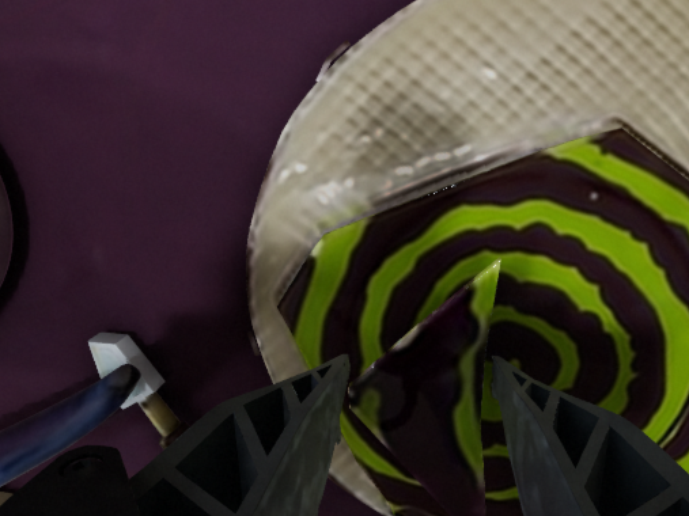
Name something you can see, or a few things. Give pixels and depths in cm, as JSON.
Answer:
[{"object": "glass shard", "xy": [439, 412], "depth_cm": 11.7}]

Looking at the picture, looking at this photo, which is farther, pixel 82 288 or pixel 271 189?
pixel 82 288

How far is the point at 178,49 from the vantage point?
5.62 inches

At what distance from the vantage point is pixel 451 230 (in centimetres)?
13.4

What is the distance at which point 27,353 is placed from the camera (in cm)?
17.2

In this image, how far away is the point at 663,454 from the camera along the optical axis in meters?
0.063

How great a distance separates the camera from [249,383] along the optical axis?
0.552 feet

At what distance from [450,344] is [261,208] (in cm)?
6.9

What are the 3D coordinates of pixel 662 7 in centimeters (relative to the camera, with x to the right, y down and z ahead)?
(8.6, -6.8, 11.3)

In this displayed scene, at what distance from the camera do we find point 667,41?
0.115m

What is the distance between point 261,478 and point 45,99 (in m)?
0.135

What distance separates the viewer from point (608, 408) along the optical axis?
0.141m

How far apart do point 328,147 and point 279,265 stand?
0.039 m

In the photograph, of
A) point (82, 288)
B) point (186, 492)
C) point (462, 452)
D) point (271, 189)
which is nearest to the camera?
point (186, 492)

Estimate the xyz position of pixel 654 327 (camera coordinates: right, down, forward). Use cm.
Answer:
(9.6, 2.2, 13.2)

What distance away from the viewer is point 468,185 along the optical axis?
0.426 feet

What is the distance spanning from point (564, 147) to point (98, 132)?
0.137 metres

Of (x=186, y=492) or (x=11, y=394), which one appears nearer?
(x=186, y=492)
